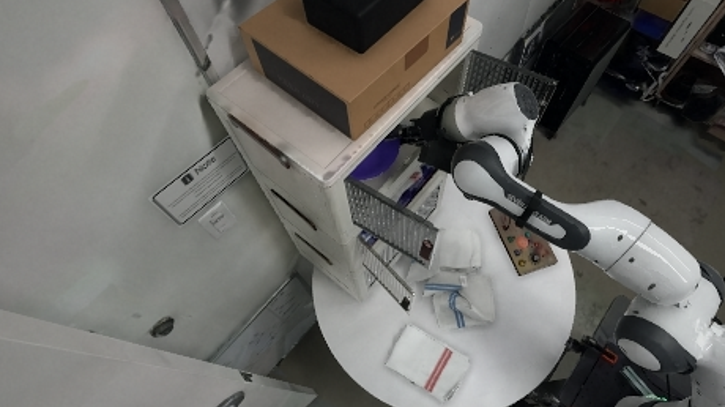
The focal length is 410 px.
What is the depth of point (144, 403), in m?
0.68
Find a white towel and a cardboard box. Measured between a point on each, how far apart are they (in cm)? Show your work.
White towel: at (464, 308), depth ~ 128.0 cm
Cardboard box: at (368, 89), depth ~ 61.3 cm
Gap across the image ~ 56.3 cm
Depth gap = 128.0 - 61.3 = 66.7 cm
Total distance = sqrt(gap across the image**2 + depth gap**2) = sqrt(56.3**2 + 66.7**2) = 87.3 cm
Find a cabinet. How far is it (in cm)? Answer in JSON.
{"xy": [322, 204], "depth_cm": 74.7}
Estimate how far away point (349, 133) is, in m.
0.67
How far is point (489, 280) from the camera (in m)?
1.40
